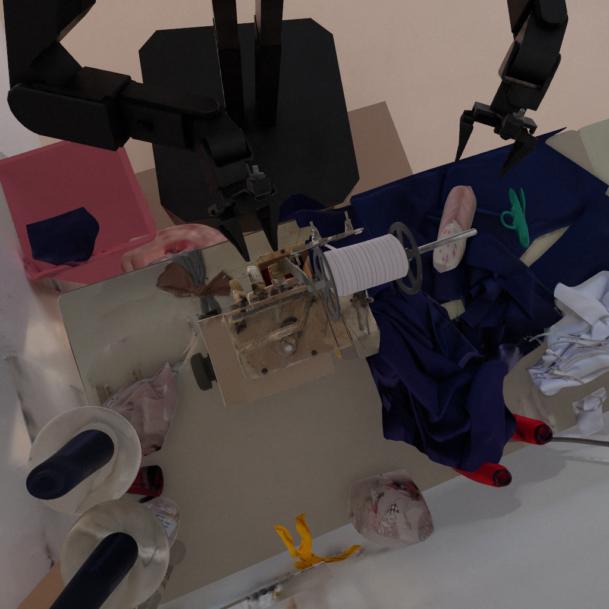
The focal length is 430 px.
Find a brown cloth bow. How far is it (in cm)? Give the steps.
Position in the image: (172, 278)
Opposite edges: (160, 274), (230, 290)
Span in pixels = sqrt((230 - 160)^2 + (290 - 274)^2) = 72 px
Real span ≈ 12.7 cm
Depth = focal length * real span / span in pixels = 430 * 12.7 / 72 = 75.8 cm
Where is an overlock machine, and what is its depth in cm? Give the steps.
Position in the image: (260, 341)
Opposite edges: (291, 250), (378, 349)
Span in pixels = sqrt((378 - 291)^2 + (349 - 250)^2) = 132 px
Real span ≈ 19.5 cm
Depth = focal length * real span / span in pixels = 430 * 19.5 / 132 = 63.5 cm
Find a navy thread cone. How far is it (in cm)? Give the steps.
Position in the image: (94, 575)
Opposite edges: (81, 565), (113, 590)
Span in pixels = sqrt((113 - 81)^2 + (590 - 565)^2) = 41 px
Real span ≈ 4.2 cm
Depth = focal length * real span / span in pixels = 430 * 4.2 / 41 = 44.0 cm
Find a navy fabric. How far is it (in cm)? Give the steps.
Position in the image: (79, 230)
Opposite edges: (31, 250), (99, 229)
Span in pixels = sqrt((99 - 31)^2 + (250 - 229)^2) = 71 px
Real span ≈ 16.7 cm
Depth = focal length * real span / span in pixels = 430 * 16.7 / 71 = 101.1 cm
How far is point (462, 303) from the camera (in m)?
0.823
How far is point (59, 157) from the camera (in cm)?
114.5
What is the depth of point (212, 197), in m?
1.278
